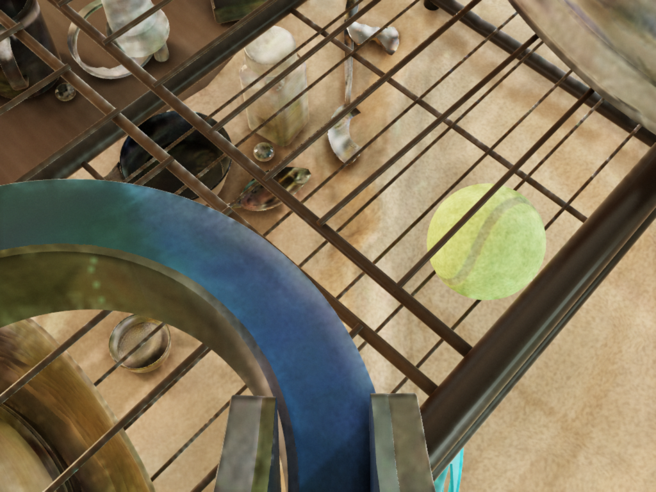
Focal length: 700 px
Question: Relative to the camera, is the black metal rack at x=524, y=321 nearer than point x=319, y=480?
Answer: No

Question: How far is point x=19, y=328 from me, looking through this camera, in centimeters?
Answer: I'd say 35.4 centimeters.

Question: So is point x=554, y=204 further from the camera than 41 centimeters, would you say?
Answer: Yes

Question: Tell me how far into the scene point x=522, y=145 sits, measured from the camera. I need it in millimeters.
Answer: Its depth is about 626 millimeters.

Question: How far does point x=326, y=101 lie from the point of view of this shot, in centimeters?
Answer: Estimated at 64.9 centimeters.

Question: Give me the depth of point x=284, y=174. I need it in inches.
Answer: The camera is 23.6 inches from point x=284, y=174.

